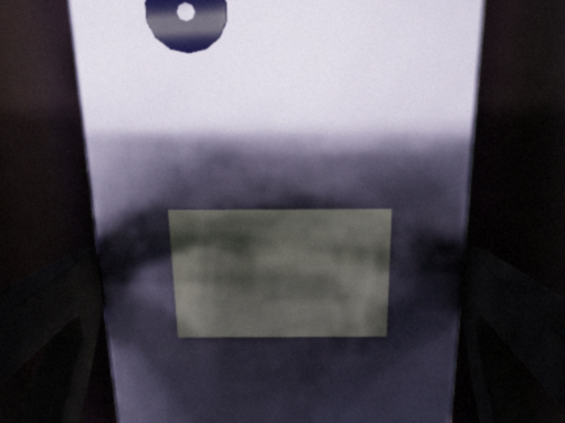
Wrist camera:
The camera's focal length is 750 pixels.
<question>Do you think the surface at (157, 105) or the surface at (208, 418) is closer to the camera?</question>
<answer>the surface at (157, 105)</answer>
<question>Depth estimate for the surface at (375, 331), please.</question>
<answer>~6 inches</answer>
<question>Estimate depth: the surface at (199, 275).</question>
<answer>~6 inches</answer>
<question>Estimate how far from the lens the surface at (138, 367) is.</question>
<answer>~6 inches</answer>
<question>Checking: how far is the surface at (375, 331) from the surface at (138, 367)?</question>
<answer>~2 inches</answer>
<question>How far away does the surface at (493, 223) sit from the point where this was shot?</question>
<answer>~6 inches</answer>
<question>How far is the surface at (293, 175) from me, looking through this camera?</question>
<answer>~6 inches</answer>
